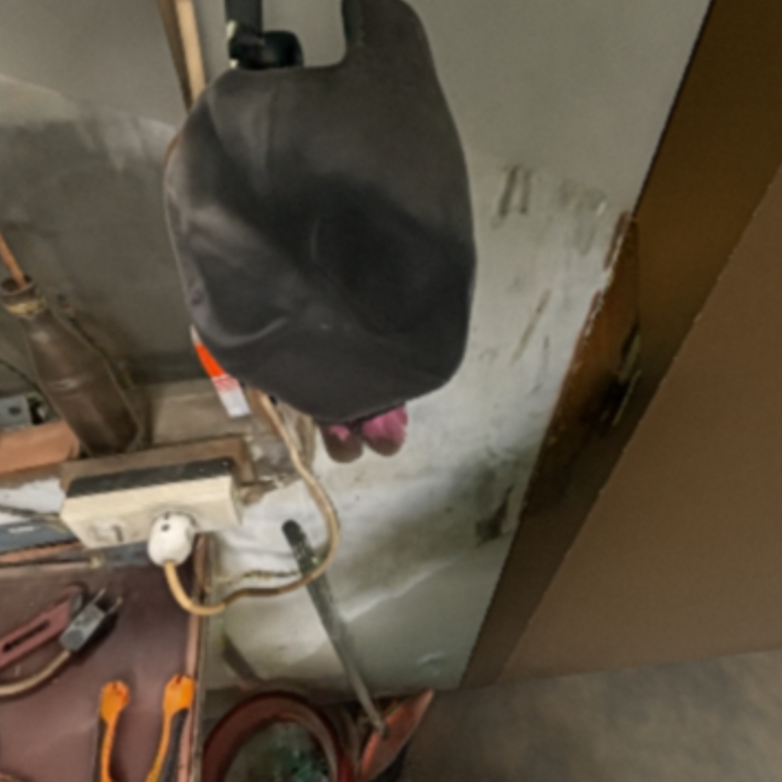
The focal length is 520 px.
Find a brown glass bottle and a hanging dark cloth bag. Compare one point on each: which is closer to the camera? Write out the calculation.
Brown glass bottle: pixel (87, 408), depth ≈ 42.4 cm
Hanging dark cloth bag: pixel (307, 223), depth ≈ 22.1 cm
Compare the depths: 22.1 < 42.4
Closer: hanging dark cloth bag
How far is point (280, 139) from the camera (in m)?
0.193
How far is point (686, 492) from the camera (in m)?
0.607
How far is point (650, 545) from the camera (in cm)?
70.6
